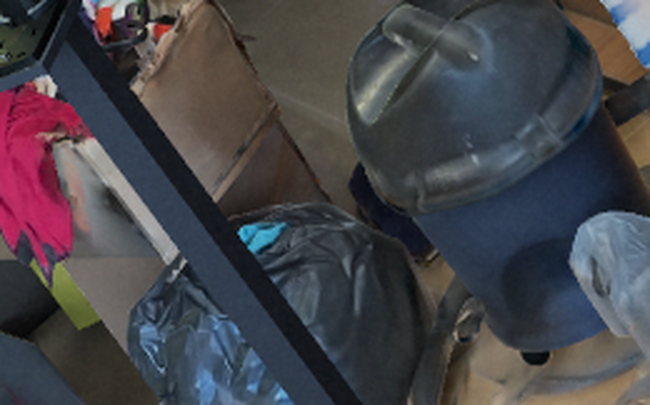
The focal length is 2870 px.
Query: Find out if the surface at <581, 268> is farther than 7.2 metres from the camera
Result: no
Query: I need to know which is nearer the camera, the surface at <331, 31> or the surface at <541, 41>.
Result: surface at <541, 41>
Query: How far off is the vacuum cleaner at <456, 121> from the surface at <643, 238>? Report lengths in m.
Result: 0.26
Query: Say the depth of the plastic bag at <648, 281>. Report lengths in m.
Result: 3.32
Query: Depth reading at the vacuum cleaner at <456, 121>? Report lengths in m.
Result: 3.32
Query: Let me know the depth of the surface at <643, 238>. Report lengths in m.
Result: 3.33
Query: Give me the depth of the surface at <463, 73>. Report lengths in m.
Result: 3.32
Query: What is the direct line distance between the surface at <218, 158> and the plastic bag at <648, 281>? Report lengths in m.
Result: 0.64
